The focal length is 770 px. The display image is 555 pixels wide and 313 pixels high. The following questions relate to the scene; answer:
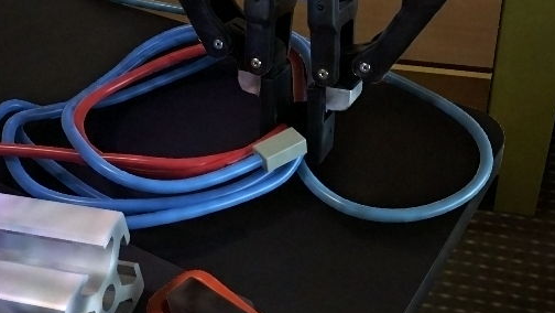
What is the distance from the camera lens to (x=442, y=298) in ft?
3.797

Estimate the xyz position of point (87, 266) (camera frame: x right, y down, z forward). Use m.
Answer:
(-0.066, 0.038, 0.266)

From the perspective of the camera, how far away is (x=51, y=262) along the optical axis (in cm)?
26.9

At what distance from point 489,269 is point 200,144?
911 mm

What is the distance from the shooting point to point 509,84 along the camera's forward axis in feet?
3.615

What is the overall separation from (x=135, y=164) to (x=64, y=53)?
152 mm

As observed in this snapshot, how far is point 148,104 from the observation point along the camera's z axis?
0.405m

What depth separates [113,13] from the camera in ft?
1.562

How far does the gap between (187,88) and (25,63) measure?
102 mm

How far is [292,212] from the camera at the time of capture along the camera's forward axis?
340mm

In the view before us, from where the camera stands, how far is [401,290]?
0.304m

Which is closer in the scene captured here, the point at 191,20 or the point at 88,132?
the point at 191,20

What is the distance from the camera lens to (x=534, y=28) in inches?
40.57

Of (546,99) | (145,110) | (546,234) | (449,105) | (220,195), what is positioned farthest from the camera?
(546,234)

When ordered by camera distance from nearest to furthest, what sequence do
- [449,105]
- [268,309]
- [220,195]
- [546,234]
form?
1. [268,309]
2. [220,195]
3. [449,105]
4. [546,234]

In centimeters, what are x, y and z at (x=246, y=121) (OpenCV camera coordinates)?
(-1.6, -1.8, 38.9)

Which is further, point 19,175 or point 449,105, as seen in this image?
point 449,105

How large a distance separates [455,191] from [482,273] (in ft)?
2.928

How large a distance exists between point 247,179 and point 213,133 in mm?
60

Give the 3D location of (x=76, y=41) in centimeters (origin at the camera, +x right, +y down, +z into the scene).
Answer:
(-11.9, -6.8, 45.6)

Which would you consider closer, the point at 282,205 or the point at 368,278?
the point at 368,278

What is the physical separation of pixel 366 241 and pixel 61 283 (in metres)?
0.132

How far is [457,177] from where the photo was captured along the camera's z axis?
1.141 feet
